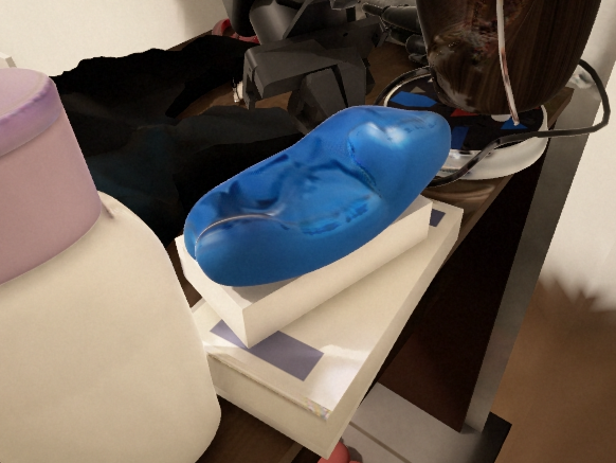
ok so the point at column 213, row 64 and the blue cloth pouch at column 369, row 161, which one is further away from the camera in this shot the point at column 213, row 64
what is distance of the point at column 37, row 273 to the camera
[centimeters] 13.5 cm
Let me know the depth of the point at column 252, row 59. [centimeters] 30.9 cm
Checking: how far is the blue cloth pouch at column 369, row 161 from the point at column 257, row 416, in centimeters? 14.5 cm
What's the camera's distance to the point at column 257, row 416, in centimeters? 25.0 cm
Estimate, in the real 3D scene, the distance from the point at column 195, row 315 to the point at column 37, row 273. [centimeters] 12.1 cm
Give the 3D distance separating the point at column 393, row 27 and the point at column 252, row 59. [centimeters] 33.4 cm
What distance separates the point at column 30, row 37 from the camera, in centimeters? 132.7 cm
